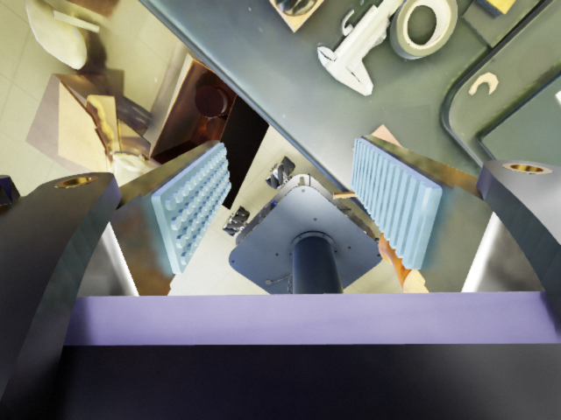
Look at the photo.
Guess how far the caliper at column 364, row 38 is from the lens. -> I'd say 26.0 cm.
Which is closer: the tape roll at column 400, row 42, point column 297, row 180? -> The closer one is the tape roll at column 400, row 42.
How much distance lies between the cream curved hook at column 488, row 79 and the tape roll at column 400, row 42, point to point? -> Around 10.4 cm, point to point.
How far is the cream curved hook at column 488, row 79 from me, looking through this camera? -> The depth is 25.6 cm.
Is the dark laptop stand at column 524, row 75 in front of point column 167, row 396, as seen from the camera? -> no
